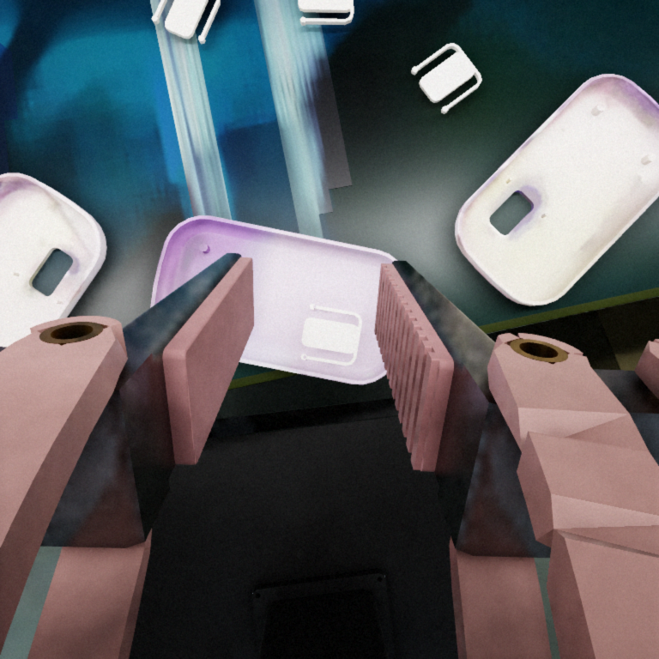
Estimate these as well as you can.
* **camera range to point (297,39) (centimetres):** 15.4
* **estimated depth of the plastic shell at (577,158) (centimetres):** 15.3
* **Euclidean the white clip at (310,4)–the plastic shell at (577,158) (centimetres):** 11.3
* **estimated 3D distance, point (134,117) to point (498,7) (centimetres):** 14.3
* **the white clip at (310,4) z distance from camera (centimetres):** 15.0
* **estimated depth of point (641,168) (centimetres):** 15.4
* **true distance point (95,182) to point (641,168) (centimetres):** 20.2
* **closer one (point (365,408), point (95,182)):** point (95,182)
